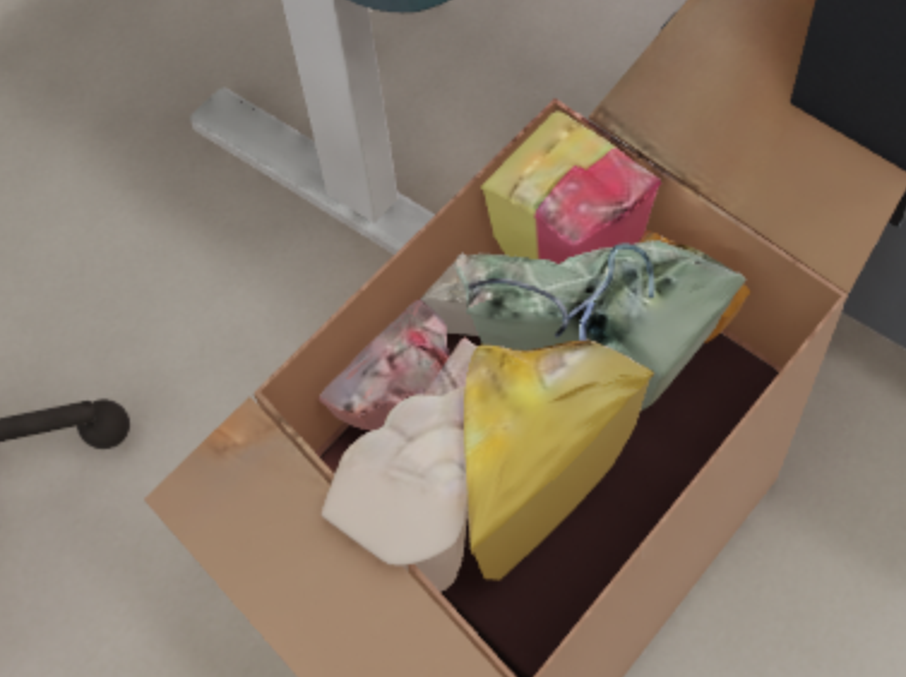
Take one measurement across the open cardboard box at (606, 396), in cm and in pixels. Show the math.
Physical size ≈ 45.7 cm
Edge pixels: (432, 218), (737, 530)
Apparent size = √((737 − 432)² + (530 − 218)²) = 436 px
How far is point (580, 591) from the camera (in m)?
1.19
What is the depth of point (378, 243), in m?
1.67
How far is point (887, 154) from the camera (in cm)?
118.7
